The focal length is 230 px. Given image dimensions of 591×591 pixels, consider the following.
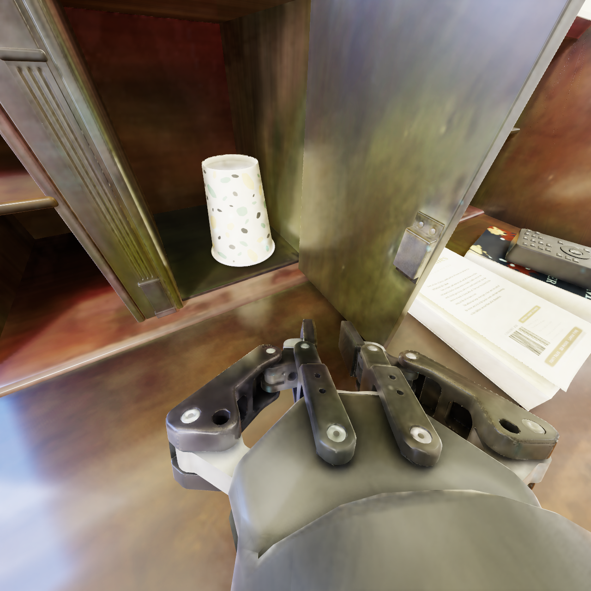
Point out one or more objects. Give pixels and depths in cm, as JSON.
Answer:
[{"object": "white speckled cup", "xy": [229, 220], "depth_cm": 26.0}, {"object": "cream book", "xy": [532, 366], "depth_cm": 17.9}, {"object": "remote control", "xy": [544, 260], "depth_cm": 26.1}]

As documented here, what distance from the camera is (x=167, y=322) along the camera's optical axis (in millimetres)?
235

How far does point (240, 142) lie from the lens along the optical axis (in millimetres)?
368

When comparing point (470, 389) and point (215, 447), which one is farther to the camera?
point (470, 389)

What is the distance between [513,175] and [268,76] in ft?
1.440

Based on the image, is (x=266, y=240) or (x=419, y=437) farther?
(x=266, y=240)

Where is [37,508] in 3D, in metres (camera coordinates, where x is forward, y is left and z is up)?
(0.139, 0.158, -0.130)

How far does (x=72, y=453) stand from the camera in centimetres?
16.0

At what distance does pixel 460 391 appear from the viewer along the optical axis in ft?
0.316

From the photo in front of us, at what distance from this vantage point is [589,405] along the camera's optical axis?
0.198m

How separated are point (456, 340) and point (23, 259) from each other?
518mm

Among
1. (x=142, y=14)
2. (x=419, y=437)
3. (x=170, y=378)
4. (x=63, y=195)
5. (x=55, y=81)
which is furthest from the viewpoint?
(x=142, y=14)

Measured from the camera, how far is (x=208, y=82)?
0.327 metres

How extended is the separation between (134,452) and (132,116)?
398mm

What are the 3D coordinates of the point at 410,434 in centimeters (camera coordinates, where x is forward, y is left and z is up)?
(6.8, -3.4, -4.1)

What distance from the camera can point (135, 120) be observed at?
313 millimetres

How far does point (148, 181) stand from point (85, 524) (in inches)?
15.92

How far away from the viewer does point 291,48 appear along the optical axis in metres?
0.203
